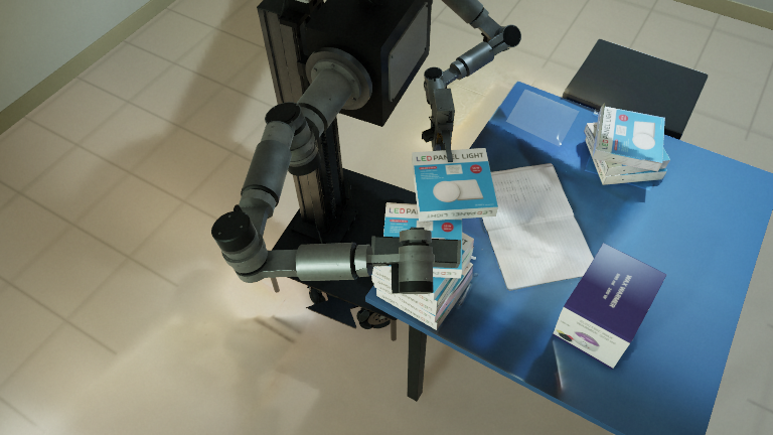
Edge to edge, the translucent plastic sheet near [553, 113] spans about 19 cm.
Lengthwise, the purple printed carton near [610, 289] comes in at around 25 cm.
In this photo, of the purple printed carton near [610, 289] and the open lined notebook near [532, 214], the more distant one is the open lined notebook.
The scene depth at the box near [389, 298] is 155 cm.
